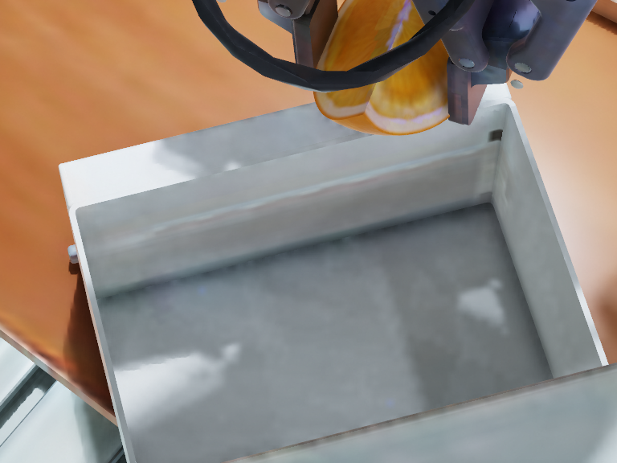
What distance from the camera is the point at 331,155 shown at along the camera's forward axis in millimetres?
915

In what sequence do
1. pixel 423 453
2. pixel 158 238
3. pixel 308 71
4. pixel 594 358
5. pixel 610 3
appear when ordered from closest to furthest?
1. pixel 308 71
2. pixel 423 453
3. pixel 594 358
4. pixel 158 238
5. pixel 610 3

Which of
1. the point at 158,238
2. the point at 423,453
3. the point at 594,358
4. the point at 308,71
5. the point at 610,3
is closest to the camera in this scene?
the point at 308,71

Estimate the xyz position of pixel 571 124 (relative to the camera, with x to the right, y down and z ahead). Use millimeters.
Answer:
(97, -39, 1009)

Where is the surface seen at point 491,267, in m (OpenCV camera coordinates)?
(0.066, 0.013, 0.983)

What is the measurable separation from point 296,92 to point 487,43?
0.192 m

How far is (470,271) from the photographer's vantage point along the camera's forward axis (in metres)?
0.983

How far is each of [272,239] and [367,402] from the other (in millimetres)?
67

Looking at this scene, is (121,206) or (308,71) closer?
(308,71)

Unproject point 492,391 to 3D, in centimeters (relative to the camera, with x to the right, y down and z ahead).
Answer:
(6.5, 5.7, 96.7)

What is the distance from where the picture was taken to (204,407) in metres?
0.967

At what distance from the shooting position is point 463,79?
850 millimetres

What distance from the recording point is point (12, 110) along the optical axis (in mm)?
1016

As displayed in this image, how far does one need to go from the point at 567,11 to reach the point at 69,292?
270mm

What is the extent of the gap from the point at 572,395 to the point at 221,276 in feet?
0.787

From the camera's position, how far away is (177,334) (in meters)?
0.977

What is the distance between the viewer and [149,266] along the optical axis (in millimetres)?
966

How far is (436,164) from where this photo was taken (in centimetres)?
94.6

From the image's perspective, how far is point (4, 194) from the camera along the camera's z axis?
1.004 metres

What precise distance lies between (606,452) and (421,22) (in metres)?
0.168

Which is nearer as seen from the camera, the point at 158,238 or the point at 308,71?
the point at 308,71

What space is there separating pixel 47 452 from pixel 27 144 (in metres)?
0.118

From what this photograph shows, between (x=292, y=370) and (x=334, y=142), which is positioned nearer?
(x=334, y=142)
